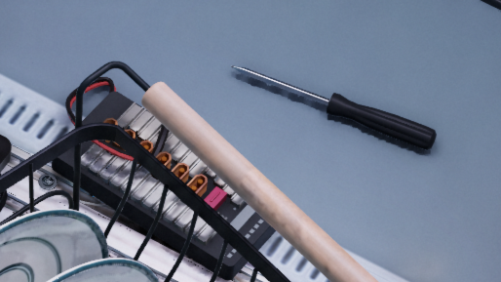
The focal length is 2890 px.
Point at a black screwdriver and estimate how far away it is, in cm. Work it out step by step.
Pixel: (334, 105)
Opposite edges: (231, 66), (434, 141)
Span in the image = √((434 - 231)² + (141 - 66)²) = 216 px
Real span ≈ 14.8 cm
Depth = focal length × real span / span in the image = 2890 × 14.8 / 216 = 198.0 cm
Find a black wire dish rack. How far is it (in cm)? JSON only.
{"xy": [323, 247], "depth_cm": 164.2}
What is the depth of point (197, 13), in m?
2.000
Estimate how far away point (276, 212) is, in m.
1.656
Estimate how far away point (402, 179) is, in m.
1.929
